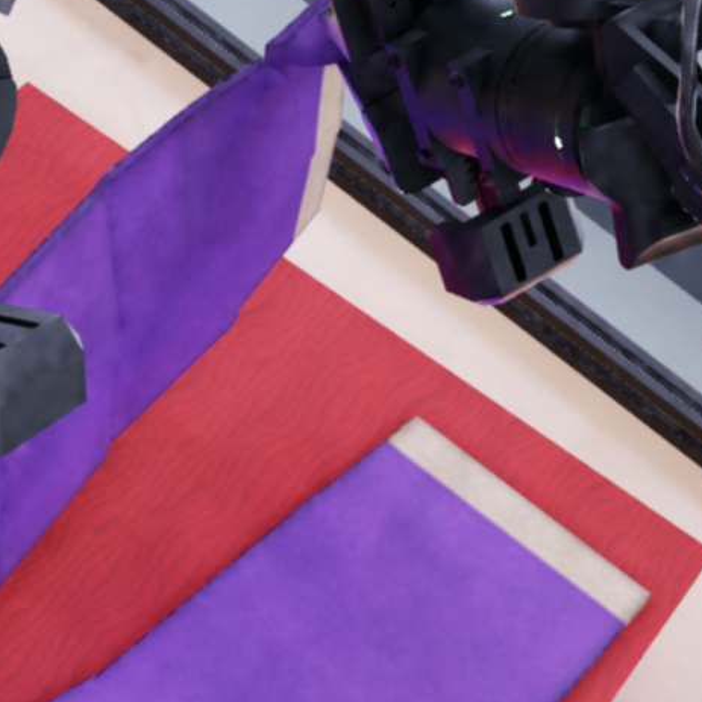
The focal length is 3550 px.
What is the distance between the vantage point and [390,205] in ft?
5.514

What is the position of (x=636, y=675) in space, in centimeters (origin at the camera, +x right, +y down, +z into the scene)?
(12.4, 14.1, 154.4)

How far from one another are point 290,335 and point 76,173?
0.117 meters

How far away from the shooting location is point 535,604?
1.437 metres

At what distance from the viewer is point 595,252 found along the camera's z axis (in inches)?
119.28

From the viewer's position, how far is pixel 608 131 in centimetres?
116.3

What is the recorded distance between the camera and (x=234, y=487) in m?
1.427

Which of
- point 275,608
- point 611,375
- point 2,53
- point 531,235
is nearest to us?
point 2,53

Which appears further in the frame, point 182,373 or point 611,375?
point 611,375

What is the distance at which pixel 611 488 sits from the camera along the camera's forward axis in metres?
1.505

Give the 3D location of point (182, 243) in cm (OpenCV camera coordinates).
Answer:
(-6.4, -4.1, 134.3)

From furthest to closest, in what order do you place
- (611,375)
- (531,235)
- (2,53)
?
(611,375) → (531,235) → (2,53)

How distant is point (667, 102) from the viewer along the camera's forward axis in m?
1.123

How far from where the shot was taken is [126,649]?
1.350 meters

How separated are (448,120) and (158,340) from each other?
0.183 m

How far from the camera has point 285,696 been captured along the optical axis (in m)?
1.357

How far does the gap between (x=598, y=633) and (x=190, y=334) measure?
210mm

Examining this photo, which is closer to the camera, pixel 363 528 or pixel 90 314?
pixel 90 314

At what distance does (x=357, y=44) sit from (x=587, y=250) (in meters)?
1.765

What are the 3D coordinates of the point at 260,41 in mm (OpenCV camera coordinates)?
(-78, -266, 3057)

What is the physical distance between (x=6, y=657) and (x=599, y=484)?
299 millimetres

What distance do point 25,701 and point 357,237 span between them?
416mm

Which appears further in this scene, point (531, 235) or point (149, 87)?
point (149, 87)
